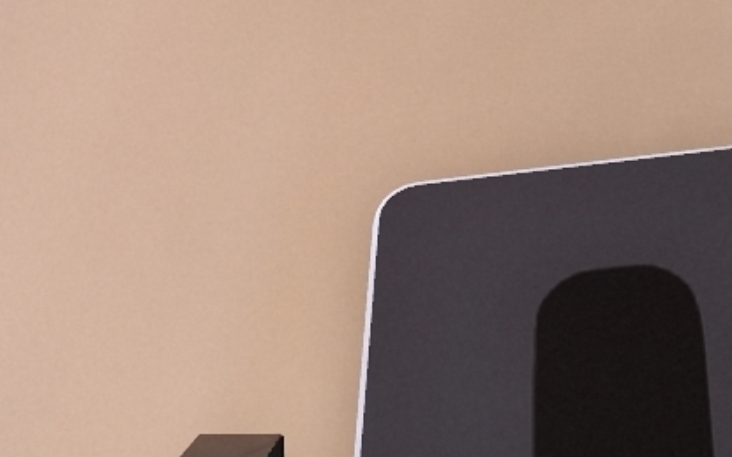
Less than 2.7 inches between the lens and point (503, 456)? (Y/N)

N.

Tell me the distance from the viewpoint to point (450, 364). Use inches.

7.2 inches.

Distance, point (387, 329) to point (687, 223)? Use inches.

My estimate is 1.5 inches.

